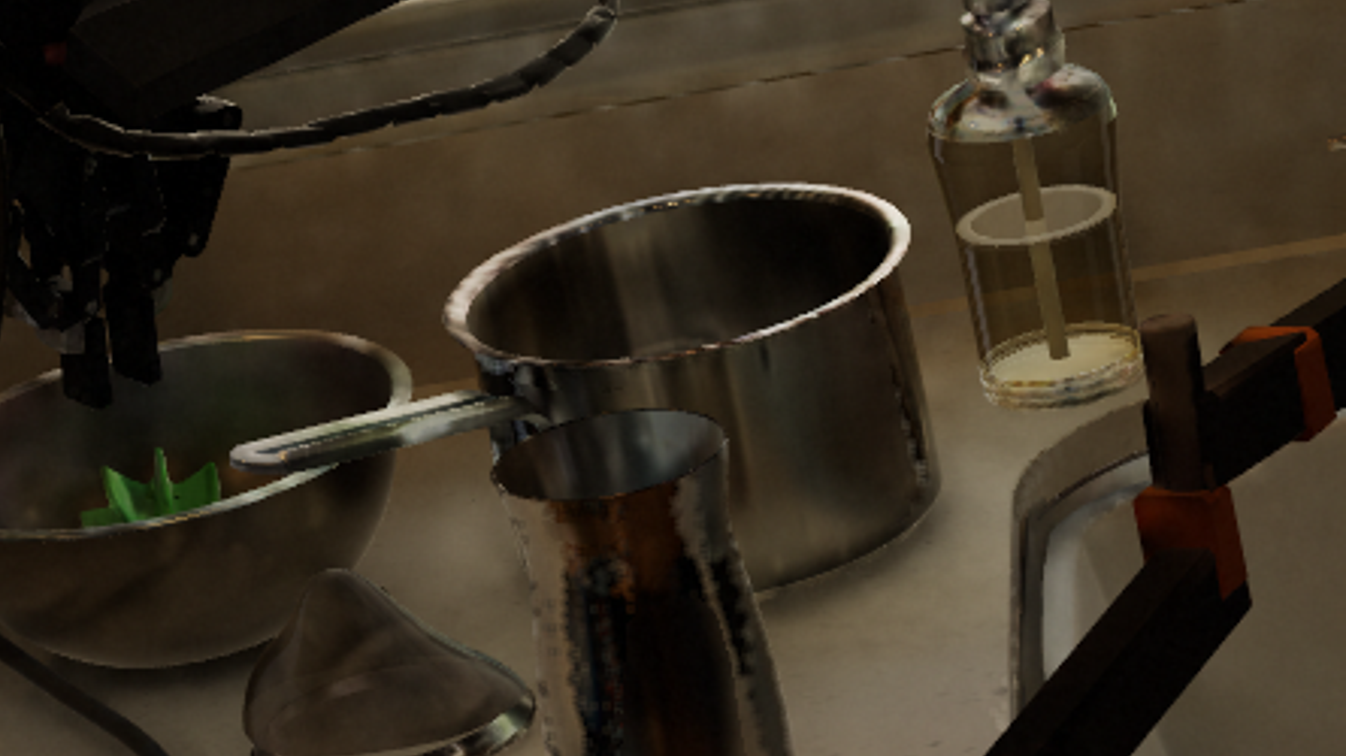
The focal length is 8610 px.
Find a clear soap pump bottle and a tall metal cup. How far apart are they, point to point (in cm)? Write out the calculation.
Clear soap pump bottle: at (1035, 192), depth ≈ 322.2 cm
Tall metal cup: at (588, 518), depth ≈ 282.5 cm
Offset across the image ≈ 21.6 cm
Depth offset = 322.2 - 282.5 = 39.7 cm
Distance = √(offset across the image² + depth offset²) = √(21.6² + 39.7²) = 45.2 cm
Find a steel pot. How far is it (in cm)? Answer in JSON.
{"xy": [751, 322], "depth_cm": 326.6}
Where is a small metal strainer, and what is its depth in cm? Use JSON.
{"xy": [373, 687], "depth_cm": 305.0}
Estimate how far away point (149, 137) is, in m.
2.81
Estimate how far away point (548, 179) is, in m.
3.40
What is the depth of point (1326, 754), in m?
3.27
